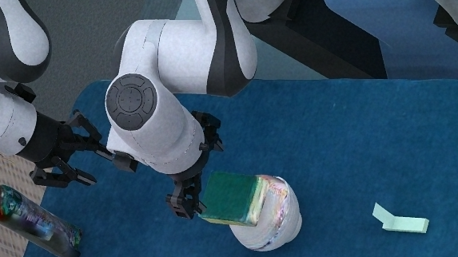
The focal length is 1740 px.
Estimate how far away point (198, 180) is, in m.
2.415
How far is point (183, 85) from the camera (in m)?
2.244
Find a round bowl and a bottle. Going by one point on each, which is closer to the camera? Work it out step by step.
Round bowl: pixel (294, 216), depth ≈ 259.6 cm
Bottle: pixel (48, 231), depth ≈ 299.3 cm
Depths: 259.6 < 299.3
Answer: round bowl
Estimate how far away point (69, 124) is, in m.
2.705
